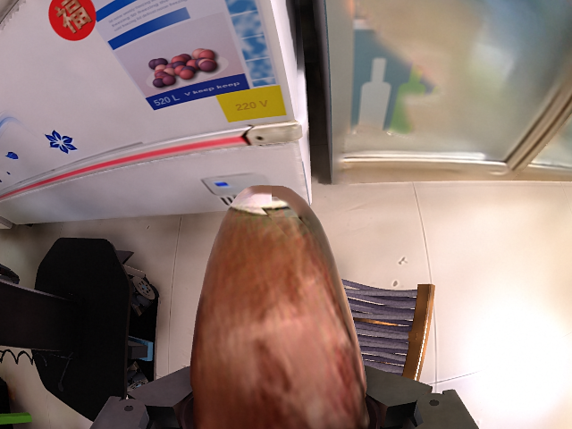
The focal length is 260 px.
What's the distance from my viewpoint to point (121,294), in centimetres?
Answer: I'd estimate 50.2 centimetres.
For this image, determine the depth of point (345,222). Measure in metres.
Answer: Close to 0.755 metres.
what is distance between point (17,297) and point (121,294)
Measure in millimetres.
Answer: I'd say 272 millimetres.
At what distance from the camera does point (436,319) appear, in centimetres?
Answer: 59.5 centimetres, roughly.
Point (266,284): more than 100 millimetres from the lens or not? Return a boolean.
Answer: True
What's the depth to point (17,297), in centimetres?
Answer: Roughly 31.2 centimetres from the viewpoint.
